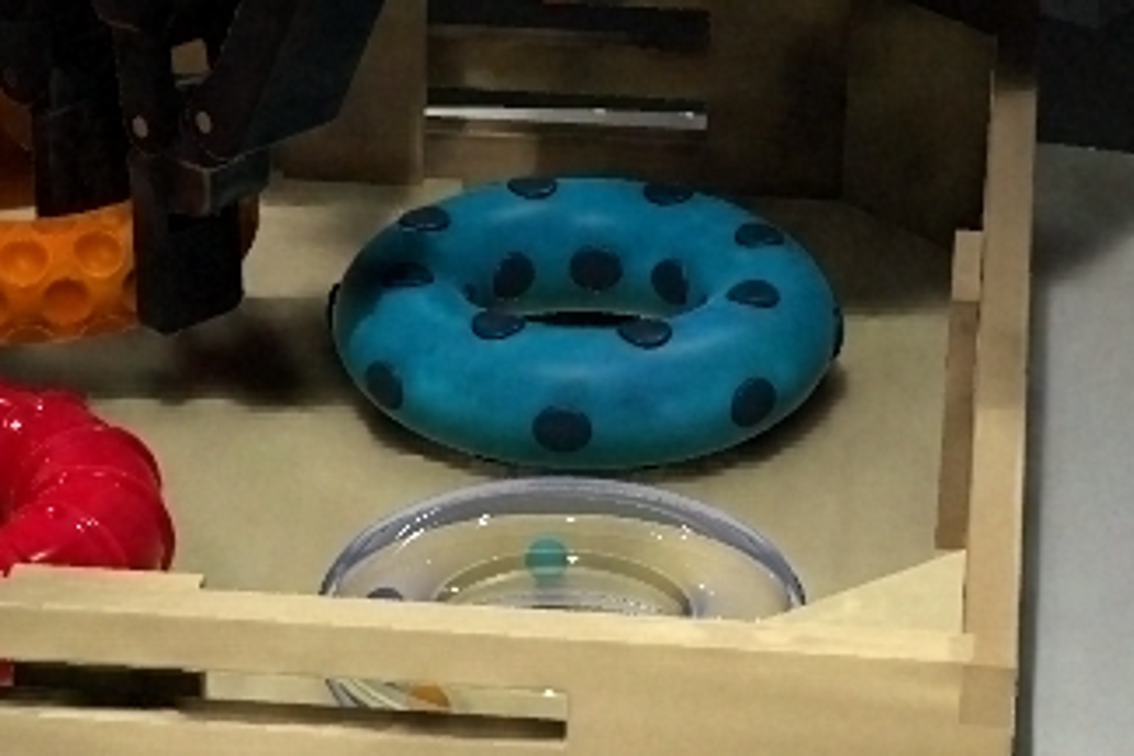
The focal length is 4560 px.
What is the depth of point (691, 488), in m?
0.85
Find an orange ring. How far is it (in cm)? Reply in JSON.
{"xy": [50, 285], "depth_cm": 85.3}
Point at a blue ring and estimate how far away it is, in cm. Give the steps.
Pixel: (442, 285)
Edges: (326, 311), (842, 335)
Size in the image = √((842 − 326)² + (335 − 311)²) = 517 px
Physical size ≈ 9.9 cm
Distance = focal length × physical size ÷ size in the image = 4560 × 9.9 ÷ 517 = 87.3 cm
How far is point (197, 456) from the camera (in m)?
0.86
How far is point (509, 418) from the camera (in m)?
0.84
